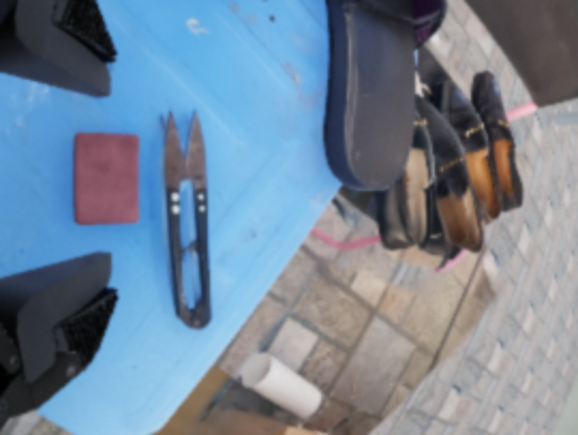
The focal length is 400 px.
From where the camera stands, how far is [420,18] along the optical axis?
1.061 ft

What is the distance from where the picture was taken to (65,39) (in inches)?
4.54

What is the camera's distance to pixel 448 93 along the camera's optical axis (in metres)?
0.648

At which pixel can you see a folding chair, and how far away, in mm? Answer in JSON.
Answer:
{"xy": [572, 3], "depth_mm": 499}

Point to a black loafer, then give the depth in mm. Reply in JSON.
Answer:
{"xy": [487, 108], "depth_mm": 707}

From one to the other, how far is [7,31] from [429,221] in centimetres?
58.0

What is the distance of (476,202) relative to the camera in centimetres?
64.4

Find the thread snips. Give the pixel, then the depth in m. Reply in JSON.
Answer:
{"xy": [185, 172], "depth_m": 0.238}

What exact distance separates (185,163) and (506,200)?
0.744 metres

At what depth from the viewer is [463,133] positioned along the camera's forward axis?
65.5cm

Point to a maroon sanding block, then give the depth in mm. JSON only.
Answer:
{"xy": [103, 198], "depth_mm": 205}

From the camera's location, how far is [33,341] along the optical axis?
0.100 meters

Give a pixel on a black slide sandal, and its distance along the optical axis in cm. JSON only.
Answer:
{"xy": [412, 5], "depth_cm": 33.1}

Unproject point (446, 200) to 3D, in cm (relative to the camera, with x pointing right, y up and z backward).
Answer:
(24.9, 2.3, -60.0)

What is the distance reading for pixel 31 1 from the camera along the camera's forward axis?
89mm

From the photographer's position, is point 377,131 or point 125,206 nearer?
point 125,206

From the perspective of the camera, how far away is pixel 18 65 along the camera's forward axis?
105 millimetres

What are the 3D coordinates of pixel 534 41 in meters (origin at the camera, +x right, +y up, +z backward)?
(0.464, 0.307, -0.596)

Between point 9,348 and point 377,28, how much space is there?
0.330 metres

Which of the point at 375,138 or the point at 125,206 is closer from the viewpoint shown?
the point at 125,206

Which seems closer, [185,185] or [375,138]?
[185,185]

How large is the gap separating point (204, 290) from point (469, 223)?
569 millimetres
